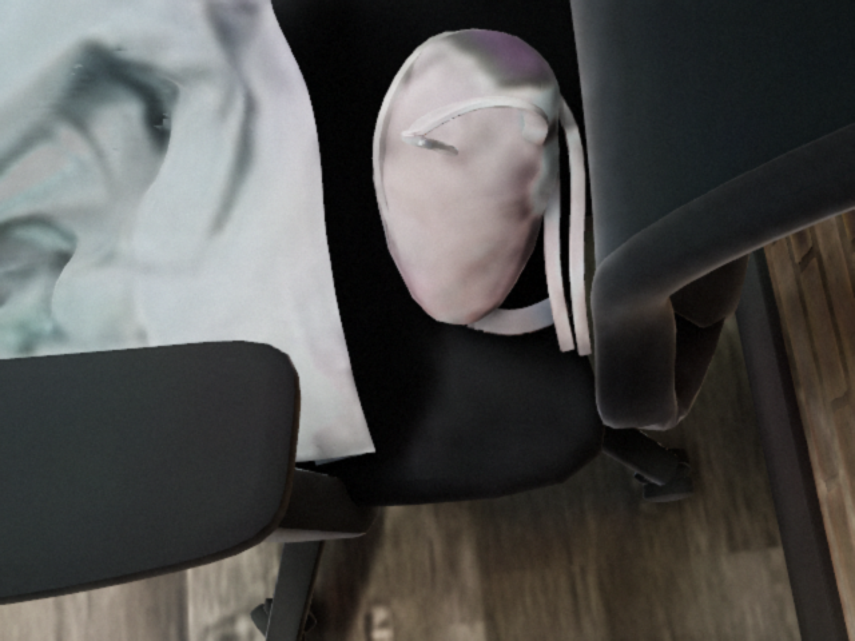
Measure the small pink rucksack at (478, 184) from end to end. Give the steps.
True size ≈ 18.6 cm
Edge pixels: (473, 29), (484, 332)
Apparent size = √((484 - 473)² + (332 - 29)²) = 303 px
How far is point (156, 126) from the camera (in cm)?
62.9
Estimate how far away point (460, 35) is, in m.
0.59
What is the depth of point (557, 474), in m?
0.68
